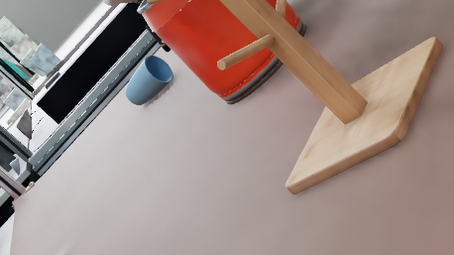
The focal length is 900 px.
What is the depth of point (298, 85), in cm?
123.0
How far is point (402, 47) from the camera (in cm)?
101.4
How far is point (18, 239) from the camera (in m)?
2.161
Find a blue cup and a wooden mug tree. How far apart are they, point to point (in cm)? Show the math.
Blue cup: at (157, 79), depth ≈ 202.3 cm
Wooden mug tree: at (391, 92), depth ≈ 90.8 cm
Difference across the image ≈ 25.4 cm
Depth difference = 202.3 - 90.8 = 111.5 cm
Total distance = √(difference across the image² + depth difference²) = √(25.4² + 111.5²) = 114.4 cm
